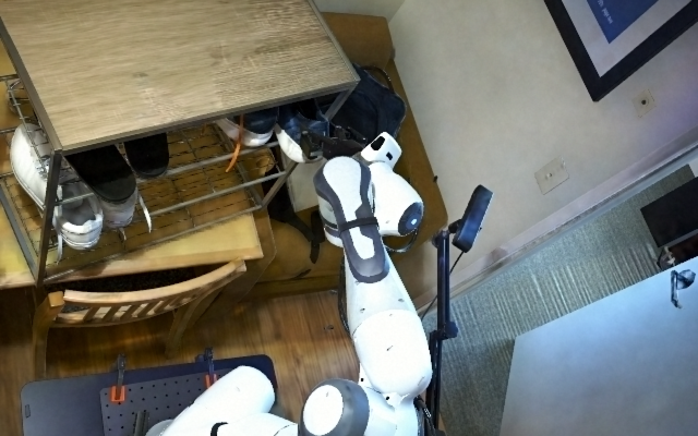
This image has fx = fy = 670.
Query: Of pixel column 526, row 390 and the metal shoe rack @ column 71, row 74, which one is farther from the camera? Use a full sentence.
Result: Of the metal shoe rack @ column 71, row 74 and pixel column 526, row 390, the one farther from the camera is pixel column 526, row 390.
Query: Could you check which is nearer to the camera, pixel column 13, row 279 or pixel column 266, row 171? Use a full sentence.
Result: Of pixel column 13, row 279 and pixel column 266, row 171, the shallower in depth is pixel column 13, row 279.
Query: Need depth of pixel column 493, row 14 from the camera. Use a full sentence.
Result: As far as I can tell, pixel column 493, row 14 is 2.05 m from the camera.
Query: I'm trying to tell which is farther from the camera, pixel column 634, row 125 or pixel column 273, row 226. Use a full sentence.
Result: Of pixel column 634, row 125 and pixel column 273, row 226, the more distant from the viewpoint is pixel column 273, row 226.
